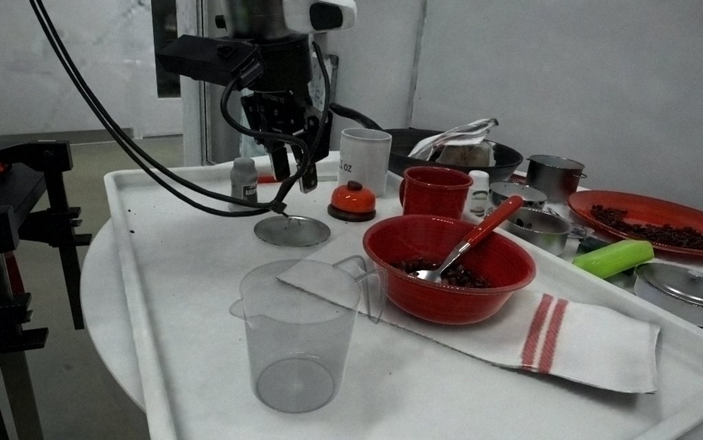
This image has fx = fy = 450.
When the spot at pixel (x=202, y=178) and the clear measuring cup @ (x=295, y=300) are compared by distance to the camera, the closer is the clear measuring cup @ (x=295, y=300).
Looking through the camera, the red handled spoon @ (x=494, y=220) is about 48 centimeters away.
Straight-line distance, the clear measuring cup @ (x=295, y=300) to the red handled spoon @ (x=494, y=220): 25 centimeters.
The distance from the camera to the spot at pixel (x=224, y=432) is 29 centimeters.
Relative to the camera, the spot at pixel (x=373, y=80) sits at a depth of 144 centimeters.
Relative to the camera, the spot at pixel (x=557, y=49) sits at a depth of 102 centimeters.
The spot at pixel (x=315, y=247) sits 55 centimeters from the camera.
